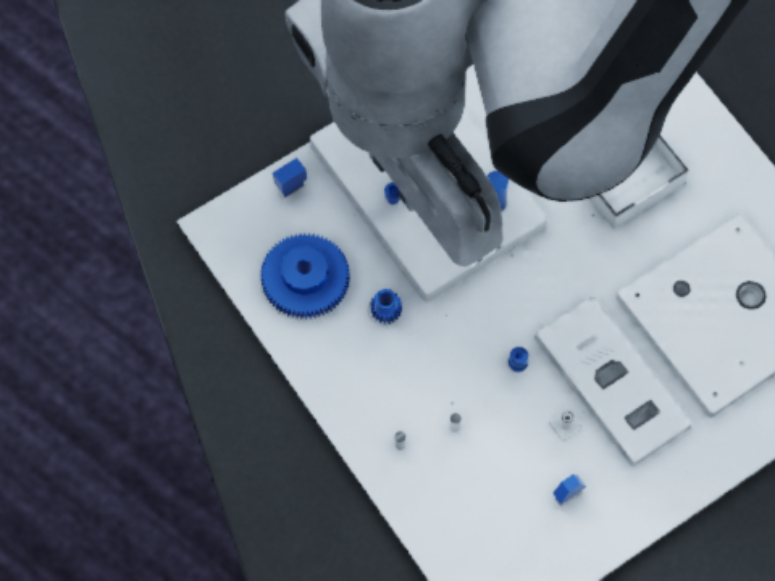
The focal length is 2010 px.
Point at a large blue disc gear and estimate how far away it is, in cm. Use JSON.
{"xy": [276, 265], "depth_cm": 141.6}
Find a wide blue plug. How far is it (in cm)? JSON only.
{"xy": [288, 181], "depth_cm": 142.5}
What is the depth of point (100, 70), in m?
1.490
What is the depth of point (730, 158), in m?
1.474
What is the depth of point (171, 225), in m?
1.444
